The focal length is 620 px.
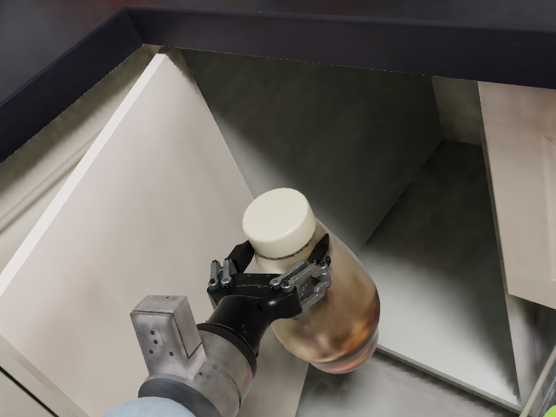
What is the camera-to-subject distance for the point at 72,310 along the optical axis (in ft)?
1.830

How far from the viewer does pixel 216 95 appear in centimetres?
81.8

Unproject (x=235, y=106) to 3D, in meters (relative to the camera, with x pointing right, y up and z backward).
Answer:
(-0.058, 0.139, -0.850)

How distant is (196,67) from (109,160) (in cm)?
22.4

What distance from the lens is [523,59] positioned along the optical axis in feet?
1.368

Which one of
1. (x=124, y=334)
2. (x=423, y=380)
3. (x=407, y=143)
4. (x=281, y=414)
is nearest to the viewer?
(x=124, y=334)

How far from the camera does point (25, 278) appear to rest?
0.512 metres

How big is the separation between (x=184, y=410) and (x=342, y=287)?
0.264 metres

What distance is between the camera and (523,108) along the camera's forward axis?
0.475 meters

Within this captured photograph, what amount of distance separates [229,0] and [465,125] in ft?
2.611

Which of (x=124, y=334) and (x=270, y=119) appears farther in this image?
(x=270, y=119)

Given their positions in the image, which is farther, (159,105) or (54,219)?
(159,105)

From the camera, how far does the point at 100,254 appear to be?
0.594 m

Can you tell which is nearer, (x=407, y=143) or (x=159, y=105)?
(x=159, y=105)

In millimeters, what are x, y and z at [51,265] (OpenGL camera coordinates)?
(-196, -49, -537)

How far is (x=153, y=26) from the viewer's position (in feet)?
2.197

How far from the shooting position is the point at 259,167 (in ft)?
3.002

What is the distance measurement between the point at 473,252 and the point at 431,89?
0.351m

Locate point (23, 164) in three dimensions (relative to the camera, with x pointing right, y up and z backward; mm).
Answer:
(-275, 47, -672)

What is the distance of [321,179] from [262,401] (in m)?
0.369

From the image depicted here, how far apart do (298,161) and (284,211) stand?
36.9 centimetres

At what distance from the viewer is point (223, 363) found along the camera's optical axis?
1.562 ft

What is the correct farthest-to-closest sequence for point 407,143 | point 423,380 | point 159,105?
point 407,143 > point 423,380 > point 159,105
